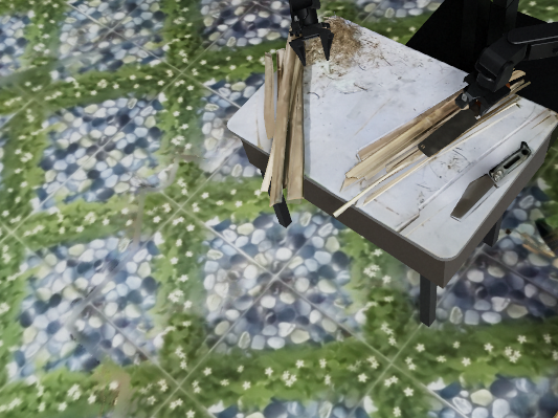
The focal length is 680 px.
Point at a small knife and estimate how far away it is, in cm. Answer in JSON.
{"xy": [500, 170], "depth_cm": 173.0}
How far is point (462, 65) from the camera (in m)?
2.381
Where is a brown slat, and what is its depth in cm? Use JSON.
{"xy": [270, 118], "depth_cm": 196.6}
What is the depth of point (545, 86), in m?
2.299
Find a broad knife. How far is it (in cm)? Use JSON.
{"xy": [456, 124], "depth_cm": 174.3}
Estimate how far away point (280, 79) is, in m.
2.030
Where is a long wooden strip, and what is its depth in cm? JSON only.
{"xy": [438, 114], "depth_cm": 185.5}
